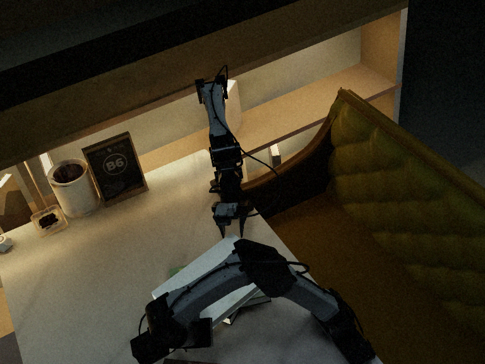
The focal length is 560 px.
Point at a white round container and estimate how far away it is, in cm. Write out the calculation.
Pixel: (68, 176)
Opposite edges: (61, 161), (89, 214)
Span in pixels = √((89 − 61)² + (214 − 161)²) = 60 px
Physical span ≈ 20.0 cm
Distance from the camera = focal length × physical span / span in pixels = 560 × 20.0 / 60 = 186.7 cm
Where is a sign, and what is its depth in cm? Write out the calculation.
Pixel: (119, 150)
Opposite edges: (92, 178), (138, 160)
Span in pixels = √((138 − 92)² + (178 − 160)²) = 49 px
Physical span ≈ 16.1 cm
Distance from the camera = focal length × physical span / span in pixels = 560 × 16.1 / 49 = 184.0 cm
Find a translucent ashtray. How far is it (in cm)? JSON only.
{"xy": [48, 224], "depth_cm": 185.6}
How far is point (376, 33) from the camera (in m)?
2.433
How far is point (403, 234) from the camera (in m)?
1.933
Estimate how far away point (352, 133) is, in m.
2.012
